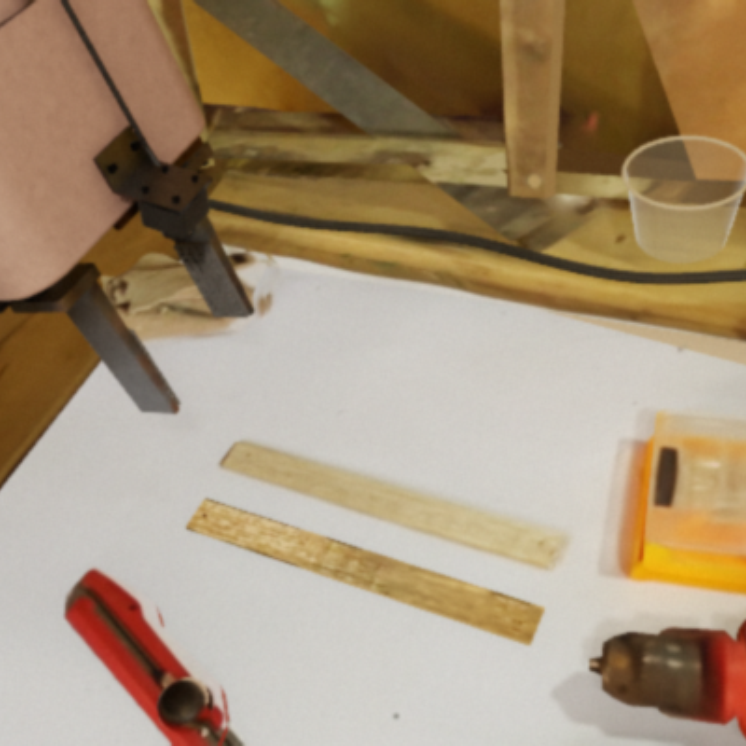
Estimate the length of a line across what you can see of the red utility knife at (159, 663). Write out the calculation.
Actual size ≈ 3.5 cm
Edge pixels: (127, 691), (181, 645)
Size in pixels = √((181 − 127)² + (691 − 645)²) = 71 px
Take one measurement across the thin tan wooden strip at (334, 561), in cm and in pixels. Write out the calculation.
Actual size ≈ 20.6 cm
Edge pixels: (192, 515), (536, 626)
Size in pixels = √((536 − 192)² + (626 − 515)²) = 361 px
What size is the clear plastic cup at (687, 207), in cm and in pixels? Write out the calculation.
Actual size ≈ 8.5 cm
Edge pixels: (687, 136), (687, 262)
Size in pixels = 262 − 136 = 126 px
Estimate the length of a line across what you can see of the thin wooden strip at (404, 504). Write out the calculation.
Actual size ≈ 20.8 cm
Edge pixels: (229, 451), (561, 553)
Size in pixels = √((561 − 229)² + (553 − 451)²) = 347 px
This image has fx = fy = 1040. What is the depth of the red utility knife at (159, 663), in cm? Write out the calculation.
Distance = focal length × actual size ÷ size in pixels = 1040 × 3.5 ÷ 71 = 51.3 cm
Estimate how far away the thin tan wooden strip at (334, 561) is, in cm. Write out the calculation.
Distance = focal length × actual size ÷ size in pixels = 1040 × 20.6 ÷ 361 = 59.3 cm
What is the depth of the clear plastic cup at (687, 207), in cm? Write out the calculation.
Distance = focal length × actual size ÷ size in pixels = 1040 × 8.5 ÷ 126 = 70.2 cm
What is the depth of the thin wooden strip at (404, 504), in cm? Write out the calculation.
Distance = focal length × actual size ÷ size in pixels = 1040 × 20.8 ÷ 347 = 62.3 cm
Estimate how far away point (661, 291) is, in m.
0.650
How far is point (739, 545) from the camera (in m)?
0.501
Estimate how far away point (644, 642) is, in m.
0.459
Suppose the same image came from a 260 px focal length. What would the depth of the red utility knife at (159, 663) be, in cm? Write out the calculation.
Distance = focal length × actual size ÷ size in pixels = 260 × 3.5 ÷ 71 = 12.8 cm
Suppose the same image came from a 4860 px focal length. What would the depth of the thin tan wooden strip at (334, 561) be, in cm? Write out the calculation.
Distance = focal length × actual size ÷ size in pixels = 4860 × 20.6 ÷ 361 = 277.3 cm
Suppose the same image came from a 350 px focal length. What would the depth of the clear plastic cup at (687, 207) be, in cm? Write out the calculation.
Distance = focal length × actual size ÷ size in pixels = 350 × 8.5 ÷ 126 = 23.6 cm
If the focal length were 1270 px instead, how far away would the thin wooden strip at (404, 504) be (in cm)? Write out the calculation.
Distance = focal length × actual size ÷ size in pixels = 1270 × 20.8 ÷ 347 = 76.1 cm
